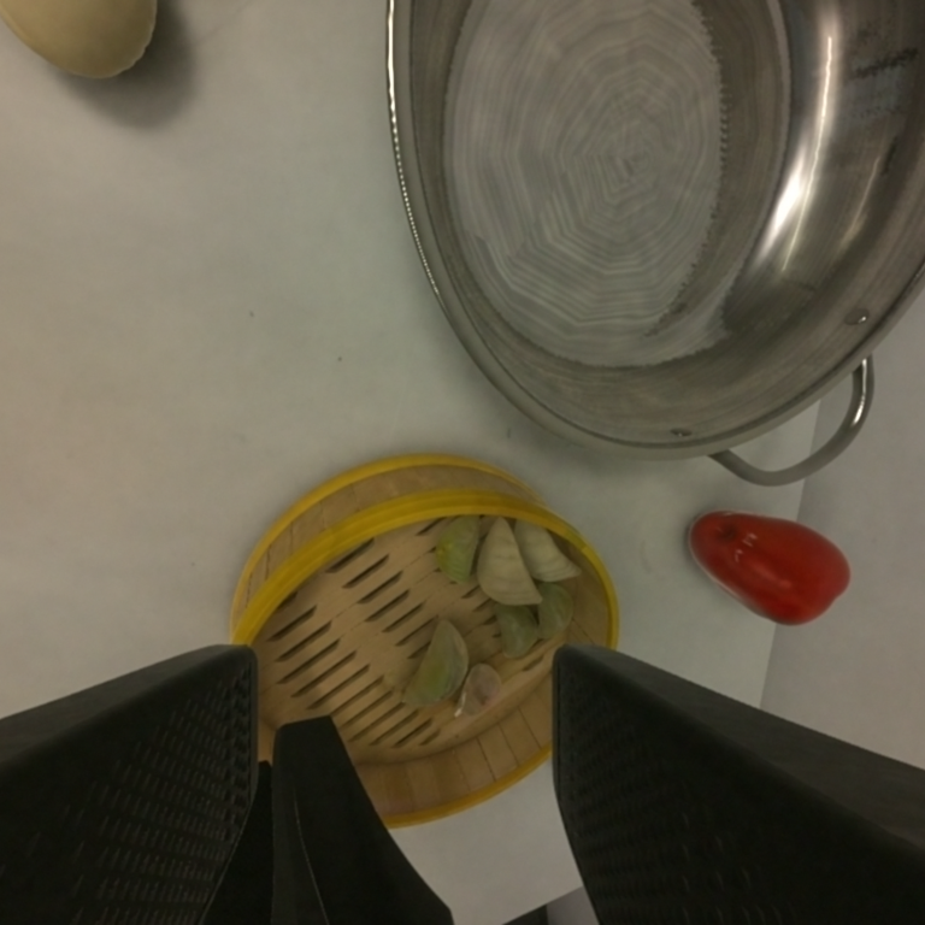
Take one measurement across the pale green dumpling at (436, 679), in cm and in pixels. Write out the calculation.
True span ≈ 4.7 cm
Opposite edges: (424, 705), (459, 633)
Span in the image = √((459 − 424)² + (705 − 633)²) = 80 px
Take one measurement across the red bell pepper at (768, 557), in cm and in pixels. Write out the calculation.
True span ≈ 7.1 cm
Opposite edges: (738, 603), (793, 520)
Span in the image = √((793 − 738)² + (603 − 520)²) = 100 px
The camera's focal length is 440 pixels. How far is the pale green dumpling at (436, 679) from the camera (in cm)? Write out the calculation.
Distance = focal length × true span / span in the image = 440 × 4.7 / 80 = 25.9 cm
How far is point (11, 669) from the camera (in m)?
0.238
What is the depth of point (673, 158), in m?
0.233
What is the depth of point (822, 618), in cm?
37.6
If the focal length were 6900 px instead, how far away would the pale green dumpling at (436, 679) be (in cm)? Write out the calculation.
Distance = focal length × true span / span in the image = 6900 × 4.7 / 80 = 405.4 cm
